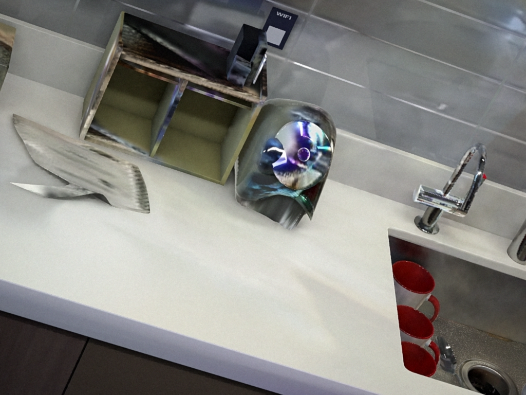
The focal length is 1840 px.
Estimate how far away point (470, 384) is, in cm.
345.3
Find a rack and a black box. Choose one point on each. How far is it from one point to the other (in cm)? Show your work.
Rack: at (170, 104), depth: about 324.6 cm
Black box: at (243, 57), depth: about 320.7 cm
Offset in the image plane: about 15.2 cm
Depth offset = 324.6 - 320.7 = 3.9 cm
Total distance = sqrt(offset in the image plane^2 + depth offset^2) = sqrt(15.2^2 + 3.9^2) = 15.7 cm
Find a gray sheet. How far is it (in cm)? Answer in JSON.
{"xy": [131, 189], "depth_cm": 319.1}
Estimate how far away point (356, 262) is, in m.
3.296
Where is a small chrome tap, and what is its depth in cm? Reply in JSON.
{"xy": [442, 202], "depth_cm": 343.6}
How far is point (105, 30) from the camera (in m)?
3.302
